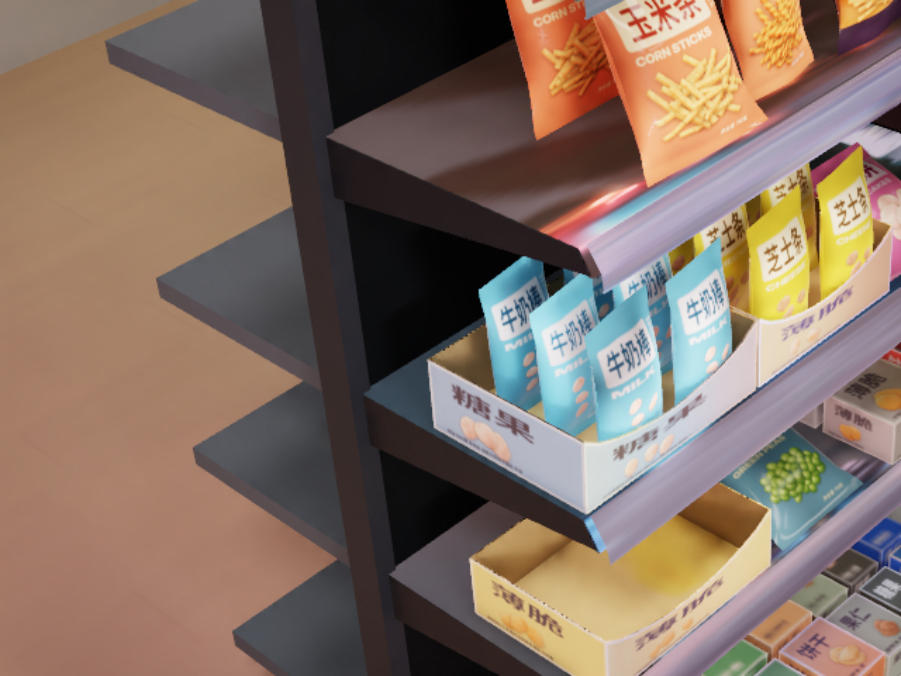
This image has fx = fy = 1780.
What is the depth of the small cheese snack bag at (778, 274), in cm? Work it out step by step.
True size ≈ 13.1 cm
Edges: (776, 204), (780, 319)
Size in pixels = √((780 − 776)² + (319 − 204)²) = 115 px
Depth = focal length × true size ÷ size in pixels = 1780 × 13.1 ÷ 115 = 202.8 cm
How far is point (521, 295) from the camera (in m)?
1.920
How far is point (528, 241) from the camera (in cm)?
169.3
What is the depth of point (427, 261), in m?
2.060
